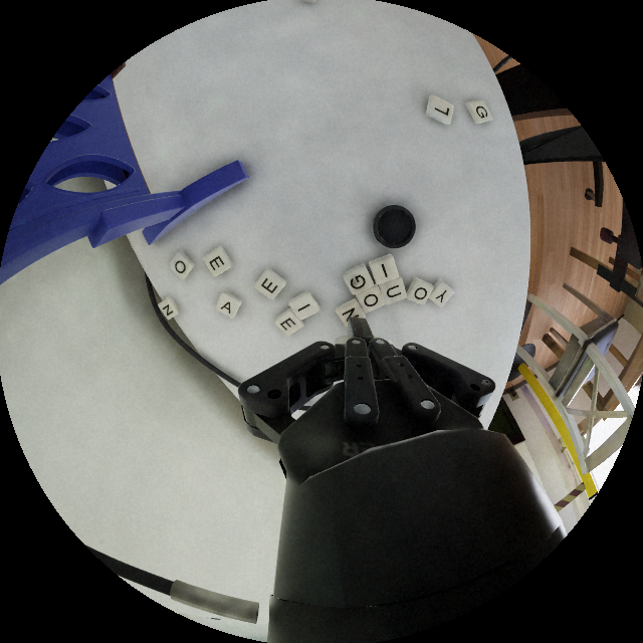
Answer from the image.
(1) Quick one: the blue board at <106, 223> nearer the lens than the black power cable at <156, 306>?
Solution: Yes
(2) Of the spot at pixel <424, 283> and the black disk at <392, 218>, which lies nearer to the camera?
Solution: The black disk at <392, 218>
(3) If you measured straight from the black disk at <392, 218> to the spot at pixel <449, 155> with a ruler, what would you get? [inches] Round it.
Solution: About 3 inches
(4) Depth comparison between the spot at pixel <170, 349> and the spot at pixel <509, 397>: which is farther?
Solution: The spot at pixel <509, 397>
